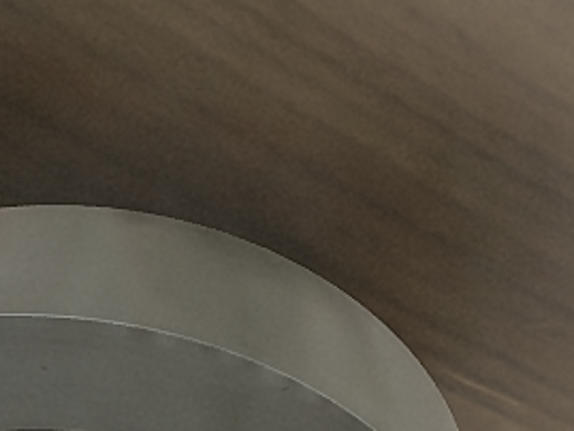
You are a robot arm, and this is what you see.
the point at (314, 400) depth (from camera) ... 15.3 cm
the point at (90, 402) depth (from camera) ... 15.5 cm
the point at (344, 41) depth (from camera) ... 18.5 cm
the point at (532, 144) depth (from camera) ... 19.3 cm
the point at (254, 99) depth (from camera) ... 19.1 cm
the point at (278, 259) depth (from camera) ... 17.0 cm
